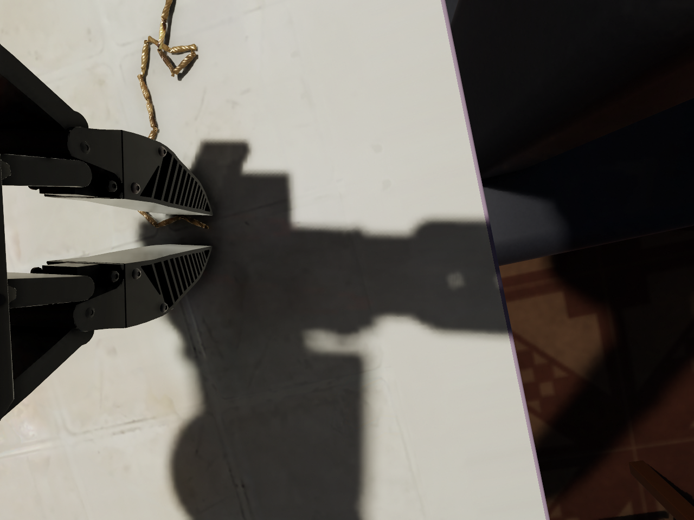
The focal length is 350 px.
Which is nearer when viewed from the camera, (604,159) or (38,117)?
(38,117)

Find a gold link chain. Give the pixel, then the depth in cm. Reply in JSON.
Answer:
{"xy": [165, 47], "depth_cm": 16.9}

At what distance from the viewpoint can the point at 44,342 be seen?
97 millimetres

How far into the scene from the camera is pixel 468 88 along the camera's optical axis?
14.57 inches

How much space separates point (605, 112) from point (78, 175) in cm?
27.7

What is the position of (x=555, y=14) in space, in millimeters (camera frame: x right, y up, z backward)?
(114, 134, -193)

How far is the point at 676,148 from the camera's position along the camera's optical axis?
20.74 inches

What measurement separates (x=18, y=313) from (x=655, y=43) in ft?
0.811

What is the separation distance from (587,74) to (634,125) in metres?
0.473

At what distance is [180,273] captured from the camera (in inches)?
6.02

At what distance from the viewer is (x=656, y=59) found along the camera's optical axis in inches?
6.00

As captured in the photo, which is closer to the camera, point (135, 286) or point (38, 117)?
point (38, 117)

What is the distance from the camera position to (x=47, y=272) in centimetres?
11.0

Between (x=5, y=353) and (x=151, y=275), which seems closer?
(x=5, y=353)

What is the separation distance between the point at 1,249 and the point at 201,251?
10.0 cm

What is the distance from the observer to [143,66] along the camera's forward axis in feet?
0.562

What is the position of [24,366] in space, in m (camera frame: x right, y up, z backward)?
(-0.082, -0.027, -0.090)

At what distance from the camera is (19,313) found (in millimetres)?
101
